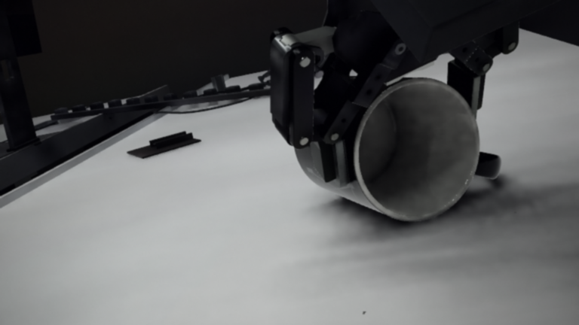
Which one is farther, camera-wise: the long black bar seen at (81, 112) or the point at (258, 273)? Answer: The long black bar seen at (81, 112), I'd say.
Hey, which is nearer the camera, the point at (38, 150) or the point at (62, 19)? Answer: Pretty sure it's the point at (38, 150).
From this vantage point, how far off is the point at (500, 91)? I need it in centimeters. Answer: Close to 74.7 centimeters.
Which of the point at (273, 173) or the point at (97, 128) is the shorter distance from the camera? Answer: The point at (273, 173) is closer to the camera.
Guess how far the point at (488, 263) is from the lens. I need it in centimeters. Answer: Close to 32.0 centimeters.
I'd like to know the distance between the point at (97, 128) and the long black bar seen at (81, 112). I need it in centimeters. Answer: My estimate is 8.3 centimeters.
